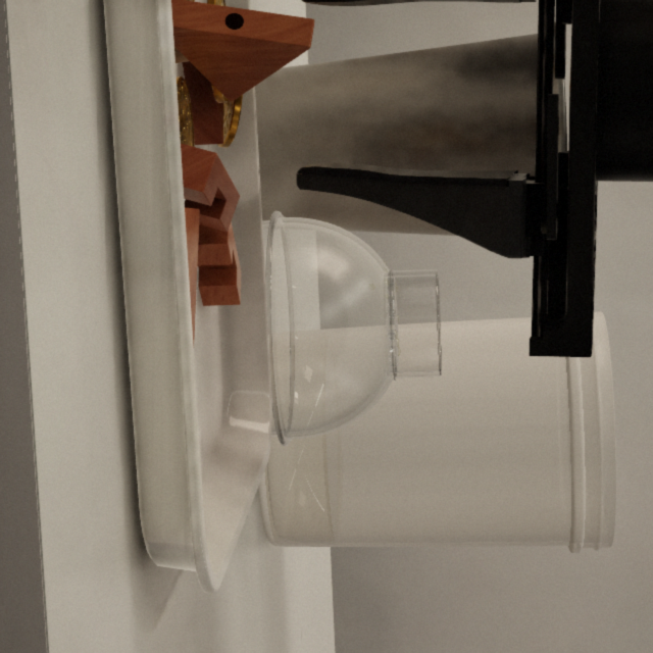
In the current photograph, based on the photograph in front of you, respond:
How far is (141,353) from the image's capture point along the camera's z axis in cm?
45.0

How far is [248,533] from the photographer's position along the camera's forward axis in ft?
2.271

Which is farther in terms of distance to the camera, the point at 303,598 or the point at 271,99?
the point at 303,598

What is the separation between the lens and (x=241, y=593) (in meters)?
0.665

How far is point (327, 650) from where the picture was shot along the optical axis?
103.5cm

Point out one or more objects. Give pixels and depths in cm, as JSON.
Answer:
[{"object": "wooden triangle", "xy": [264, 44], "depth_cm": 49.9}]

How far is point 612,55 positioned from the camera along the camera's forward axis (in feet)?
1.739

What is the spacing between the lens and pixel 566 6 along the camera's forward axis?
0.549 meters

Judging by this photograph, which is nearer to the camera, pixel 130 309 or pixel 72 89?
pixel 72 89

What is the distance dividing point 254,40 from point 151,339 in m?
0.098

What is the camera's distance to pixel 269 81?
709mm

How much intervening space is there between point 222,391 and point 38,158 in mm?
249

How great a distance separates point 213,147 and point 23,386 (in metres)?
0.253

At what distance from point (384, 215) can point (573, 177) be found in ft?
0.580

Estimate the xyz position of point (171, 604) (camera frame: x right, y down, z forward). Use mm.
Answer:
(-43, 78, 512)

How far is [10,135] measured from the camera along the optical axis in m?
0.350

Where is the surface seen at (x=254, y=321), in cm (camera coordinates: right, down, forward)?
(-2.4, -0.2, 61.2)

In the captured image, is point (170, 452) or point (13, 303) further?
point (170, 452)
